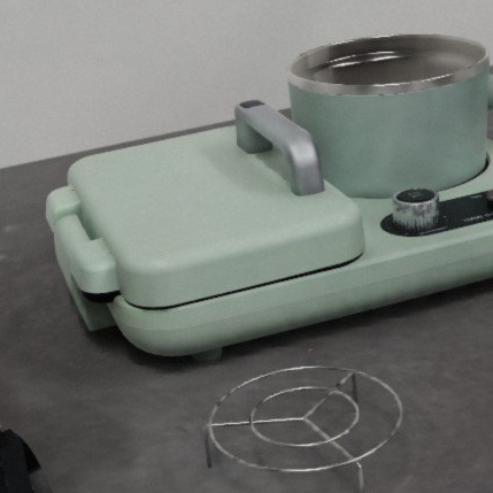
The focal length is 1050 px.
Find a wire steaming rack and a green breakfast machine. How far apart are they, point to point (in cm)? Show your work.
Wire steaming rack: at (322, 401), depth ~ 60.4 cm
Green breakfast machine: at (128, 223), depth ~ 71.4 cm
Offset in the image plane ~ 17.3 cm
Depth offset = 71.4 - 60.4 = 11.0 cm
Straight-line distance = sqrt(offset in the image plane**2 + depth offset**2) = sqrt(17.3**2 + 11.0**2) = 20.5 cm
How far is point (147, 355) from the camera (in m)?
0.74
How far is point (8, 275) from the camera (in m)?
0.89
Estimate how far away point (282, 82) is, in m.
1.24
